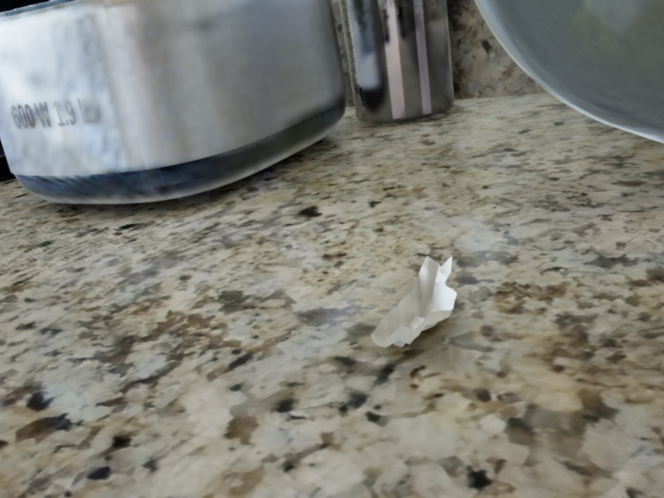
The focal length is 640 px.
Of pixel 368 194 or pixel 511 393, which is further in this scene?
pixel 368 194

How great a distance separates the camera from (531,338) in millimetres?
190

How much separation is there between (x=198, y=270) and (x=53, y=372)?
8.5cm

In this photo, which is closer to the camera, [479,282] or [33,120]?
[479,282]

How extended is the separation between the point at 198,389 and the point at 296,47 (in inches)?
11.75

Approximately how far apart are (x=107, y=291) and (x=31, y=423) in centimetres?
9.8

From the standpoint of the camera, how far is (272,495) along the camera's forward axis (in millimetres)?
146

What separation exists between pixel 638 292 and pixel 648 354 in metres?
0.037

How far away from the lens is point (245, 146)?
0.394m

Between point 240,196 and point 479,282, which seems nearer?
point 479,282

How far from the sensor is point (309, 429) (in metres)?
0.166

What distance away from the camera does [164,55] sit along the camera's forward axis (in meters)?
0.352

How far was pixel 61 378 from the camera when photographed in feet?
0.699

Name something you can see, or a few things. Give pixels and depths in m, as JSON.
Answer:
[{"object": "white scrap", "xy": [422, 303], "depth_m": 0.215}]

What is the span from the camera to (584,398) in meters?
0.161

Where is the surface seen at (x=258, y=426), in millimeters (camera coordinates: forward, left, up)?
(171, 20, -47)

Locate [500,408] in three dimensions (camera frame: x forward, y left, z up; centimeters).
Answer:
(16.2, -4.2, -4.0)

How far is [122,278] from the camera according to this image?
29.3cm
